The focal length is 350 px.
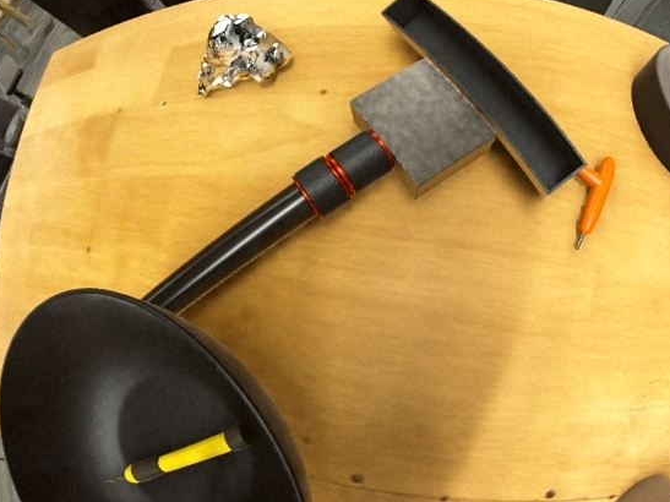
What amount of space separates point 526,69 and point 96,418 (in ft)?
1.32

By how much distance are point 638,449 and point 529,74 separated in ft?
1.07

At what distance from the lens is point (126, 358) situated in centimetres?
15.8

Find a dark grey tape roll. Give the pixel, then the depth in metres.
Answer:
(665, 97), 0.177 metres

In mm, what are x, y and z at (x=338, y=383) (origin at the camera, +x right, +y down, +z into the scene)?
(3, 93, 238)

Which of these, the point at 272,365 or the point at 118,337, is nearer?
the point at 118,337

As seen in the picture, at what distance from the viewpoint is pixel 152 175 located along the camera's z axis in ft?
0.95

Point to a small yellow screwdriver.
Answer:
(164,464)

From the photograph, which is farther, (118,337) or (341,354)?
(341,354)

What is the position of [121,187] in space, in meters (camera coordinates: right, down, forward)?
(-0.203, -0.064, 0.295)

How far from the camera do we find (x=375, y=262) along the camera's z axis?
0.24 meters

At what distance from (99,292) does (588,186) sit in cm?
31.1

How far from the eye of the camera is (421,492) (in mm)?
215

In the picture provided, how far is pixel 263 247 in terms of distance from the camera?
232 mm

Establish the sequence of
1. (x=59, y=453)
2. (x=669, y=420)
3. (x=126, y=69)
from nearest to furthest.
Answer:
(x=59, y=453) < (x=669, y=420) < (x=126, y=69)

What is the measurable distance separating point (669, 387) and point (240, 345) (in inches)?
14.29

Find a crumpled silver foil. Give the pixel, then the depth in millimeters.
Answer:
(235, 27), 239 millimeters

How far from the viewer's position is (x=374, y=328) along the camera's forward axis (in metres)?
0.24

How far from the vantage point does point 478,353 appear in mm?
225

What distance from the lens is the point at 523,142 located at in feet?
0.74
